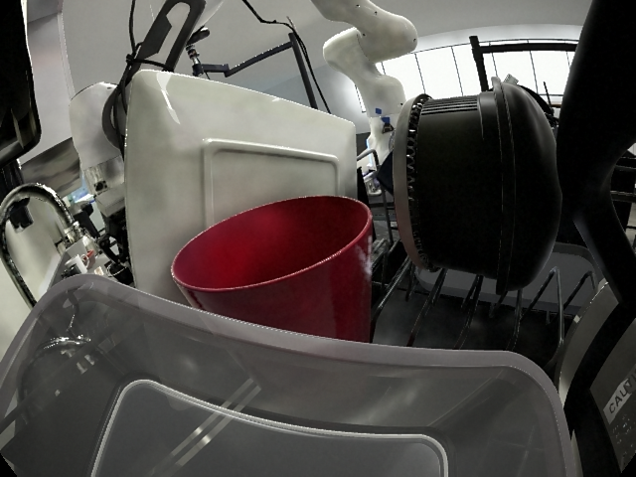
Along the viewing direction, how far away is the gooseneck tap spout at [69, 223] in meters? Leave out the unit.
0.219
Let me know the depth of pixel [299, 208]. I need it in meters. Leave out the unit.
0.131
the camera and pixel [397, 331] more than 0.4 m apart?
No
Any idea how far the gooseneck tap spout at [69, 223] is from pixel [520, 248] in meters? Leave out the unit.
0.397
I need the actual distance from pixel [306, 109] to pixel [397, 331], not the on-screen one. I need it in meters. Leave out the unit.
0.210
